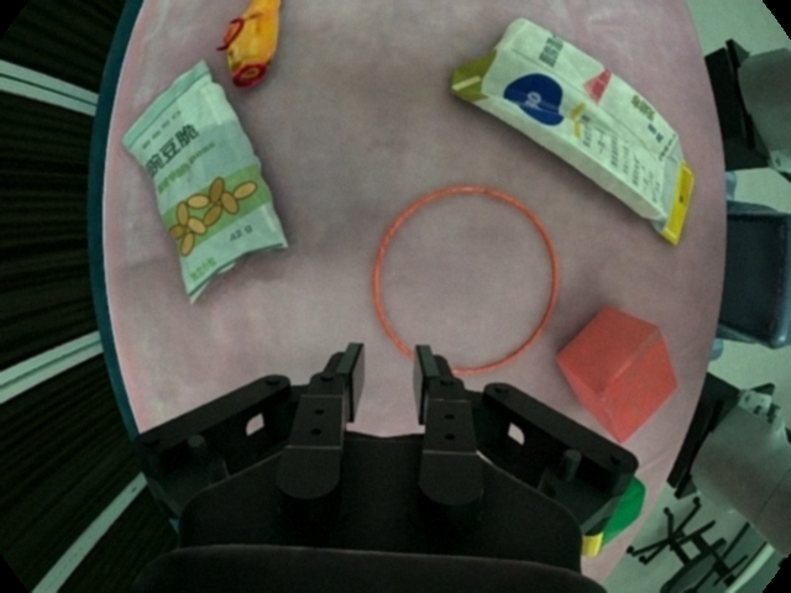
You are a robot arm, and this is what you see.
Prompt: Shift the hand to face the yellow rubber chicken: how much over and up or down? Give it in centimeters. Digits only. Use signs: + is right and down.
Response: -10.6, -21.4

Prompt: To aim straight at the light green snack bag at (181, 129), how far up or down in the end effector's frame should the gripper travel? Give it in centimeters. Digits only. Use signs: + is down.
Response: -15.3

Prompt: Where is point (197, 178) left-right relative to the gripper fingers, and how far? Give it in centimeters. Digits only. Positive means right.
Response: -14.3

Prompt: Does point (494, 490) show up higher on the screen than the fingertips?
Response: no

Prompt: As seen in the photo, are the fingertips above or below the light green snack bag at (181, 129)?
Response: below

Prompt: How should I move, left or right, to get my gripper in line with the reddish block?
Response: right

